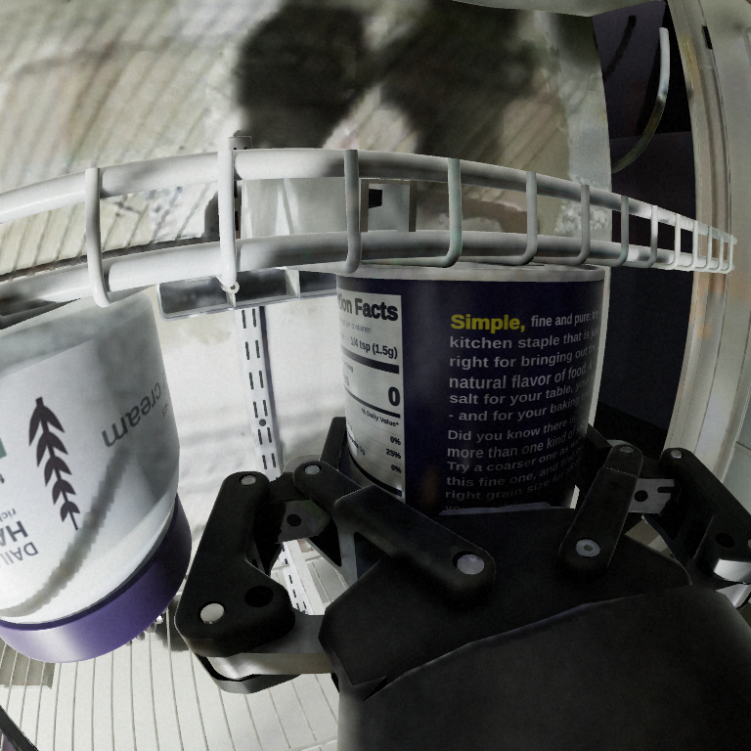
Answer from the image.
how far is pixel column 49, row 155 away from the gripper tips
Give it in mm. Format: JSON
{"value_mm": 426}
How far is pixel column 291, row 103 displaced sideways from the gripper fingers (mm)? Format: JSON Count left as positive.
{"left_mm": 125}
How far is it from the fingertips to pixel column 415, row 52 (mm)? Format: JSON
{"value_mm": 448}
